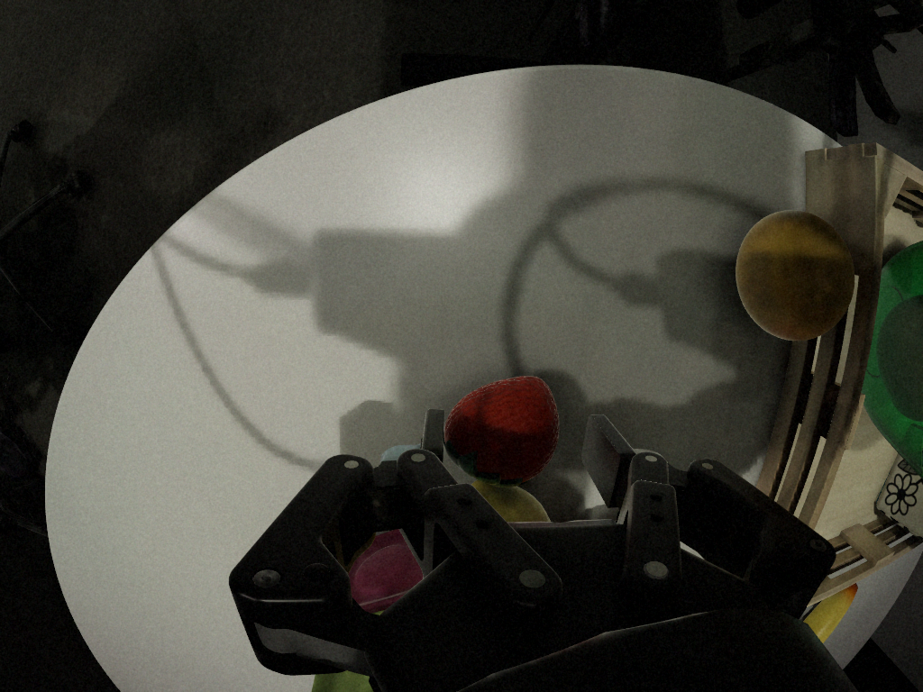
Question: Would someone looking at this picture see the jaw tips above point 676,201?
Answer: no

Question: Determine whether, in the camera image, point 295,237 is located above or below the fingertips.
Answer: above

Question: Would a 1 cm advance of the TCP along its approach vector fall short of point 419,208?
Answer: yes

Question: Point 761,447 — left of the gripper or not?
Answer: no

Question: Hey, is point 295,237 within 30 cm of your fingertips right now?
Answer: yes

